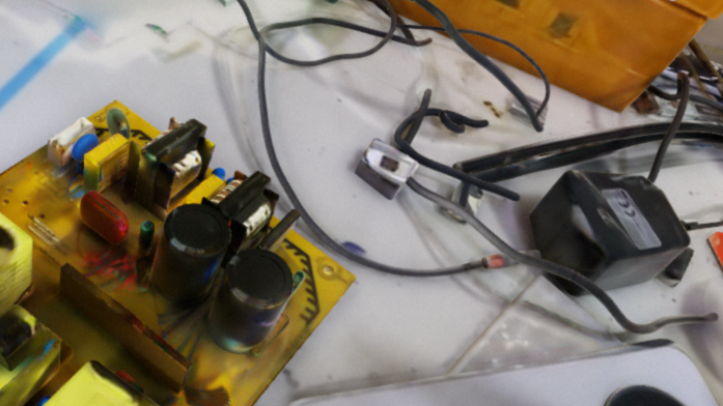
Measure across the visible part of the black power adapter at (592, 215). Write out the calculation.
Actual size ≈ 6.1 cm
Edges: (554, 183), (658, 272)
Size in pixels = √((658 - 554)² + (272 - 183)²) = 137 px
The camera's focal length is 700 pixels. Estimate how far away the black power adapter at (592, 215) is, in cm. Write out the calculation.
Depth = focal length · actual size / size in pixels = 700 · 6.1 / 137 = 31.2 cm
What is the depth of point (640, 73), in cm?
37.9
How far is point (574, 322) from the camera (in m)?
0.29
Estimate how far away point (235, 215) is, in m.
0.24
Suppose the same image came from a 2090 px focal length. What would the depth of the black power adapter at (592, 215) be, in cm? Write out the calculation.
Depth = focal length · actual size / size in pixels = 2090 · 6.1 / 137 = 93.1 cm
